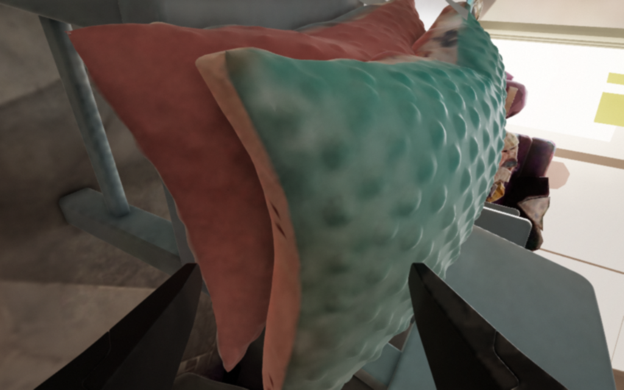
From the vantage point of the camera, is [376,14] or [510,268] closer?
[376,14]

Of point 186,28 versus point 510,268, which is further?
point 510,268

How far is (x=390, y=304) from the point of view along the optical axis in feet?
0.57

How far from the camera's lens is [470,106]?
0.19 m

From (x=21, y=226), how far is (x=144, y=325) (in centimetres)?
45.9

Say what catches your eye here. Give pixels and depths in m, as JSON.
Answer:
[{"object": "turquoise pillow", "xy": [334, 145], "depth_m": 0.119}]

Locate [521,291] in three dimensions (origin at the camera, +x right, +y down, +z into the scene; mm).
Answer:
(257, 119, 398)

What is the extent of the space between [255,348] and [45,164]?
2.221 feet

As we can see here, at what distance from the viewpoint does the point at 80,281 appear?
499 mm

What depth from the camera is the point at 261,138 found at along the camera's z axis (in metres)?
0.11

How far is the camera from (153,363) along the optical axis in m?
0.09

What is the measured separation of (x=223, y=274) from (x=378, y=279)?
4.01 inches

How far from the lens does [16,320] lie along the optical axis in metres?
0.44

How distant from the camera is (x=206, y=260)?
19.7cm

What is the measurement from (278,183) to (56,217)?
1.529 feet

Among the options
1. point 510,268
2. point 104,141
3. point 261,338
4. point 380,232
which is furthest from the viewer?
point 261,338

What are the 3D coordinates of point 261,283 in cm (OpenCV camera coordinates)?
(-3.3, 5.9, 21.5)

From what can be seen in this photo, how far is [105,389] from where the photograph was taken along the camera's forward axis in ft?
0.23
